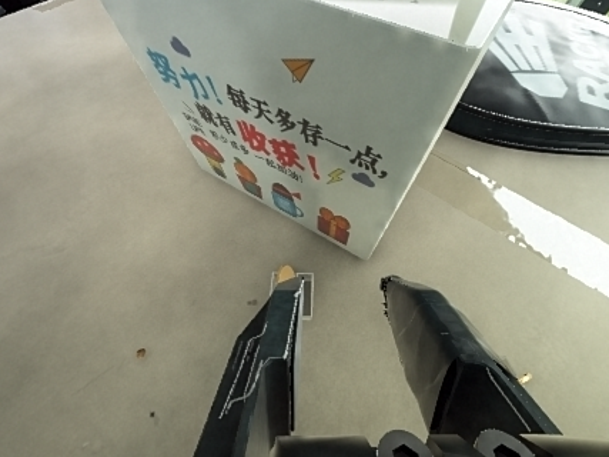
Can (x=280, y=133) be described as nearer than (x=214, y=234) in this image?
Yes

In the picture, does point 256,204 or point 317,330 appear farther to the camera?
point 256,204

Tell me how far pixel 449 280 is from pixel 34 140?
402mm

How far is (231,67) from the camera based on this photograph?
0.111 m

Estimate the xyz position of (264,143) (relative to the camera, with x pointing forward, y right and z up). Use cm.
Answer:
(14.1, -2.2, 4.7)

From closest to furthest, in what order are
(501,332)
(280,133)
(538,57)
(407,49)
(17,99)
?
(407,49) < (280,133) < (501,332) < (538,57) < (17,99)

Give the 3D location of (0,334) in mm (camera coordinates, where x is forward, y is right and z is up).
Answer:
(171, -203, -72)

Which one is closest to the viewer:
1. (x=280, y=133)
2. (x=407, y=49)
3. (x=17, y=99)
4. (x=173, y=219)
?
(x=407, y=49)

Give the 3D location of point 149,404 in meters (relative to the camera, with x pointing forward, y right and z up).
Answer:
(0.146, -0.093, -0.107)

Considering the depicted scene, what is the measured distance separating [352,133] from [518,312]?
6.80 inches

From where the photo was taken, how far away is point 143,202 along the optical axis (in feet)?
0.717

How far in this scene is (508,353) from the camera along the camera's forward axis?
0.488 feet

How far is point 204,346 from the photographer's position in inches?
6.32

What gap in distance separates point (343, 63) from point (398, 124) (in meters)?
0.027

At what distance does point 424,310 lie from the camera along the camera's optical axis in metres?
0.064

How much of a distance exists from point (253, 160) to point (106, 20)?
1.312 feet

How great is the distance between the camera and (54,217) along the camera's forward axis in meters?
0.215

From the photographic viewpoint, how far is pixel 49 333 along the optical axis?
0.170m

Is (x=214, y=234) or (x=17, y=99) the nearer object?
(x=214, y=234)

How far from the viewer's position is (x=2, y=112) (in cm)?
28.2

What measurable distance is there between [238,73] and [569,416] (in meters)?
0.257

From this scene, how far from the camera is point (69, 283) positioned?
0.610 feet

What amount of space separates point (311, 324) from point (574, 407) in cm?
16.4
